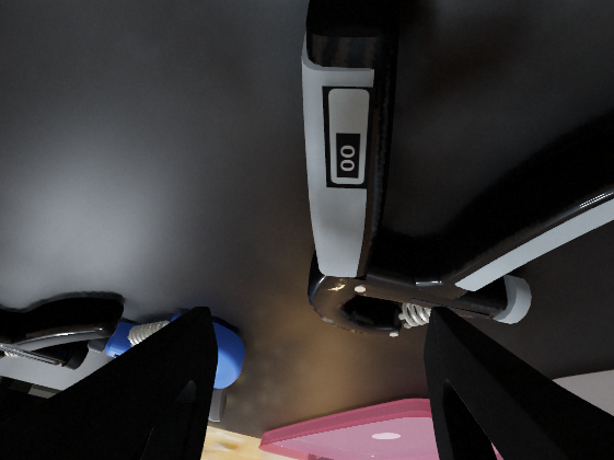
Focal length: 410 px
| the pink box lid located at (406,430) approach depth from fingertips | 19.2 cm |
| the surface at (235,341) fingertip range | 17.7 cm |
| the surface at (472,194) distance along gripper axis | 7.1 cm |
